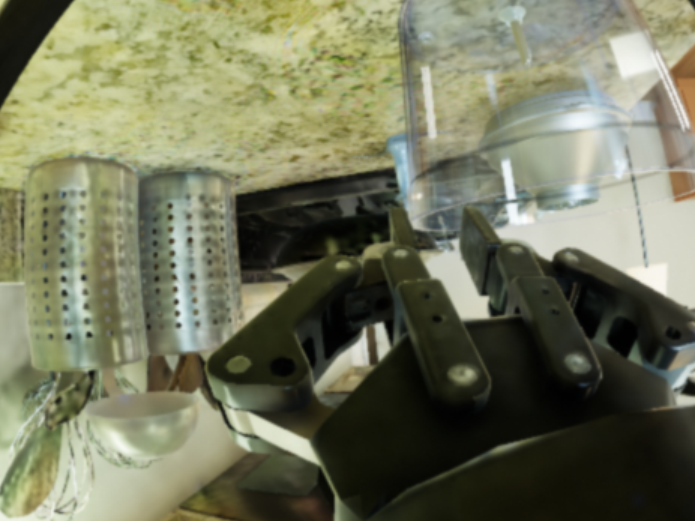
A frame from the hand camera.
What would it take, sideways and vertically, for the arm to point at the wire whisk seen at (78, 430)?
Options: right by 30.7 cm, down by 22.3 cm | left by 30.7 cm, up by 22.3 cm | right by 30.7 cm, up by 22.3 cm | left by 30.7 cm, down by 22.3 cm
left by 30.7 cm, down by 22.3 cm
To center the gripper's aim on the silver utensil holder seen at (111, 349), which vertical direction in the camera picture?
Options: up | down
down
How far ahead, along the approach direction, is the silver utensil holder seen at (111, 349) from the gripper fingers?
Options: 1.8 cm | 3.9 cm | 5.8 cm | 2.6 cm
5.8 cm
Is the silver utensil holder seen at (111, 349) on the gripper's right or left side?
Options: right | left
left
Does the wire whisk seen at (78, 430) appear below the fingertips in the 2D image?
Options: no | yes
yes
